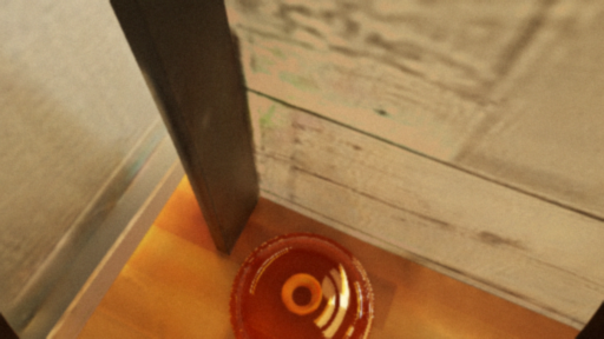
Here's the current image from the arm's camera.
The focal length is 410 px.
From the viewpoint of this photo, the spot at pixel (x=464, y=298) is 253 mm away.
The spot at pixel (x=525, y=331) sits 244 mm from the camera.
The z-distance from the camera to the spot at pixel (x=153, y=254) is 265 mm.
Measured from the camera, the spot at pixel (x=465, y=284) is 257 mm away.
